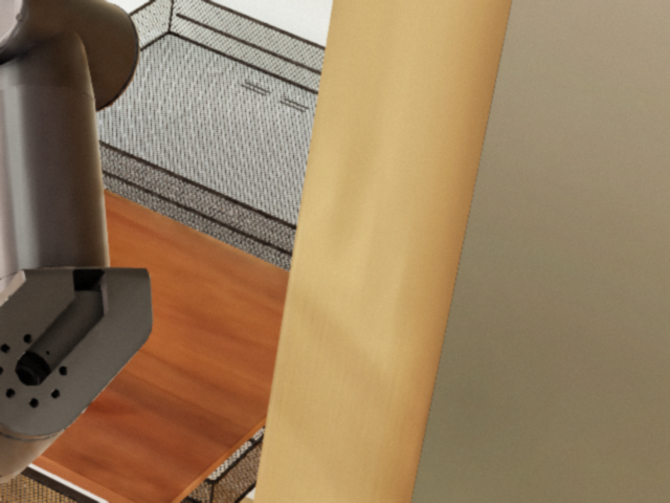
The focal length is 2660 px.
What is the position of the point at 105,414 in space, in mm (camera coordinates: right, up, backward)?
(-161, -114, -1869)

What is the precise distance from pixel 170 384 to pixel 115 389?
4.0 centimetres

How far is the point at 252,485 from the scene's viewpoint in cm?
205.7

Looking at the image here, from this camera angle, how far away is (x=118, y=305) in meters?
1.57

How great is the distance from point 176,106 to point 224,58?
10.4cm

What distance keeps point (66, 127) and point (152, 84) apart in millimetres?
696

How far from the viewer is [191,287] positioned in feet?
6.58

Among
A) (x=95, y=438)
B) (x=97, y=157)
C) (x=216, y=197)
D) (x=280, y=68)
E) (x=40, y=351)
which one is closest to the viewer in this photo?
(x=40, y=351)

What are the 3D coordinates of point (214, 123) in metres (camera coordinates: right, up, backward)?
(-0.104, 0.111, -2.294)

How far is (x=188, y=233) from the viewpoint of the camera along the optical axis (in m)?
2.06

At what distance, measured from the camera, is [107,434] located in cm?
185.2

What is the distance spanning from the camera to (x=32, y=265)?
5.274ft

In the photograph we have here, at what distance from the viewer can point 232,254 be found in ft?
6.72

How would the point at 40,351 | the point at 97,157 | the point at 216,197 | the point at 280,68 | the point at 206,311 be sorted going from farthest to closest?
the point at 280,68 > the point at 216,197 > the point at 206,311 > the point at 97,157 > the point at 40,351

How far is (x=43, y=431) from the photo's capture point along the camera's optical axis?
152.9 cm

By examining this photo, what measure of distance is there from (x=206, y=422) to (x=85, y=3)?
0.34m

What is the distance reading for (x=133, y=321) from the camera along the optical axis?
157.5 cm

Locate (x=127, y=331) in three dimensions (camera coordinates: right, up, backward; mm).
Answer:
(-123, -47, -1572)

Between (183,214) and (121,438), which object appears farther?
(183,214)

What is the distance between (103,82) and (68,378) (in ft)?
0.82

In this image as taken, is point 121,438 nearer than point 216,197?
Yes

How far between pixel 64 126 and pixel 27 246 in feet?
0.27

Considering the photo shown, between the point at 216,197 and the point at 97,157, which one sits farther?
the point at 216,197
